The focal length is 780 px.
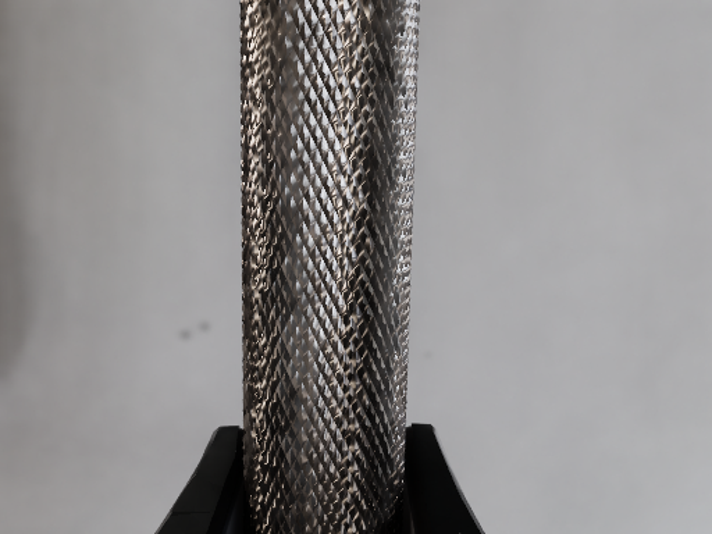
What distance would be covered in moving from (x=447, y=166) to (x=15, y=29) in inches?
3.68

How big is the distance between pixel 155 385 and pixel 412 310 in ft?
0.205

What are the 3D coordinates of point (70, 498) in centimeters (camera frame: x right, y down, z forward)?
(-6.8, 5.5, 18.7)

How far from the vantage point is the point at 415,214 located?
0.179 meters

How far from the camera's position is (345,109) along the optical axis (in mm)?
101

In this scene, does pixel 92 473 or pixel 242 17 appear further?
pixel 92 473

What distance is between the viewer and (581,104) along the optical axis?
178 millimetres

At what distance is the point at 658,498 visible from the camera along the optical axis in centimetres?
21.5

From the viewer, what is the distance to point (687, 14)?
0.175 m

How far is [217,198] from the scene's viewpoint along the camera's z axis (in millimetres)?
171

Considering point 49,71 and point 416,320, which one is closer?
point 49,71

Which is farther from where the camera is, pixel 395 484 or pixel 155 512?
pixel 155 512

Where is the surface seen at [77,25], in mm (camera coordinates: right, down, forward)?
(-55, -48, 156)

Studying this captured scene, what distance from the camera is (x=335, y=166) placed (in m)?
0.102

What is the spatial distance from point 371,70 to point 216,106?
0.235 feet

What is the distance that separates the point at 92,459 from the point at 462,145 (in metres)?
0.113

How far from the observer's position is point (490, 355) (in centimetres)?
19.3

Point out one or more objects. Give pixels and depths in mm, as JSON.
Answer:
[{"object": "dumbbell bar", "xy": [340, 205], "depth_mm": 103}]
